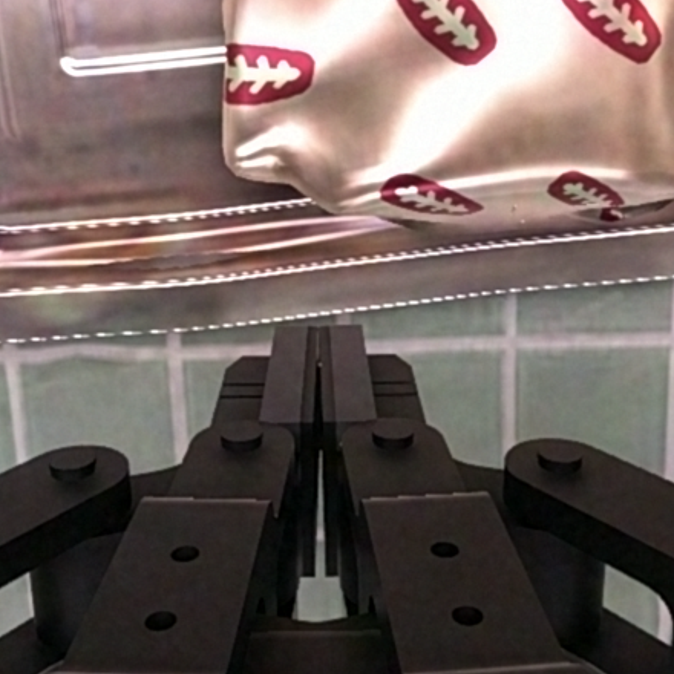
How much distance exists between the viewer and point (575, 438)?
0.24m

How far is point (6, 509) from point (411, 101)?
0.362 feet

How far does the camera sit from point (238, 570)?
0.279 feet

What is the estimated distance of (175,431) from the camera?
9.47 inches

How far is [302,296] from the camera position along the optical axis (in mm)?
219

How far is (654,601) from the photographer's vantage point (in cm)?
25.6

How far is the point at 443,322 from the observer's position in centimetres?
23.4

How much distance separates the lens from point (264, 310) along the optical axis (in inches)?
8.67

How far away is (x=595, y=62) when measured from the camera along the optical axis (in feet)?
0.58

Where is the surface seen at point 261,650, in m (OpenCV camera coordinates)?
(-0.006, 0.026, 0.085)

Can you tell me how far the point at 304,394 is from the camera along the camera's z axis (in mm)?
132

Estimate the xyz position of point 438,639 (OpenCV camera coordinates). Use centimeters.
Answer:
(0.8, 2.2, 7.7)

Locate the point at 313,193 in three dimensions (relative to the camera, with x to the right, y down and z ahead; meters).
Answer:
(-0.005, -0.028, 0.193)
